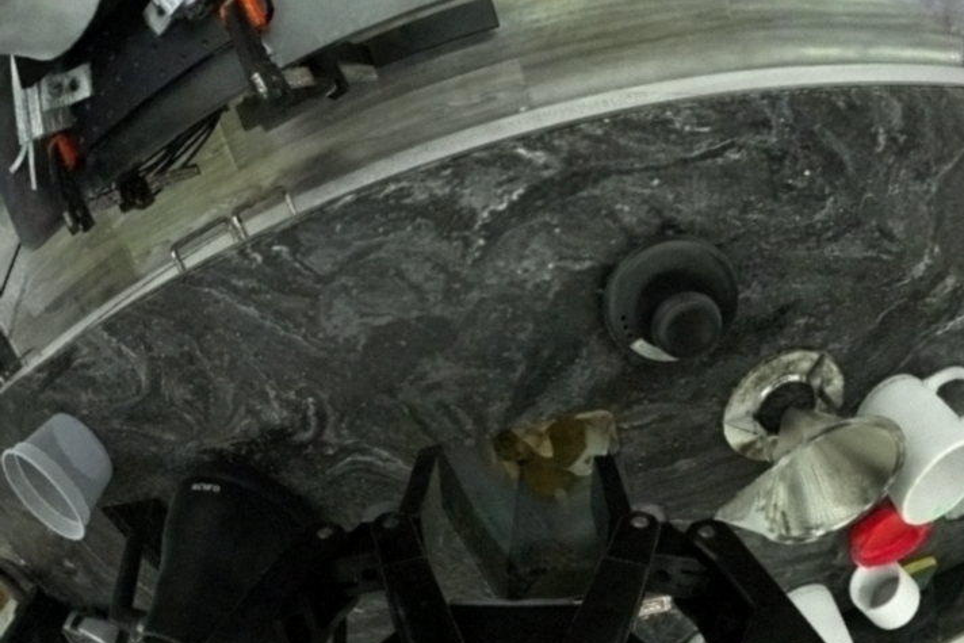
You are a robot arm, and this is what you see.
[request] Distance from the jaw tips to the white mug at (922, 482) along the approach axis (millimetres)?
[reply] ~84 millimetres
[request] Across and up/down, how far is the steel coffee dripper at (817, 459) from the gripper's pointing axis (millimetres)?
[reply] 209 millimetres right, 62 millimetres down
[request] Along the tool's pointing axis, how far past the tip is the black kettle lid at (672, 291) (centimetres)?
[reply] ~10.2 centimetres
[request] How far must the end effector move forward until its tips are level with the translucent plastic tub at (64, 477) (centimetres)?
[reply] ~9.5 centimetres
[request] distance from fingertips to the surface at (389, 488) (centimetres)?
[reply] ~22.1 centimetres
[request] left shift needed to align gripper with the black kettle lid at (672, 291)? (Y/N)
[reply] N
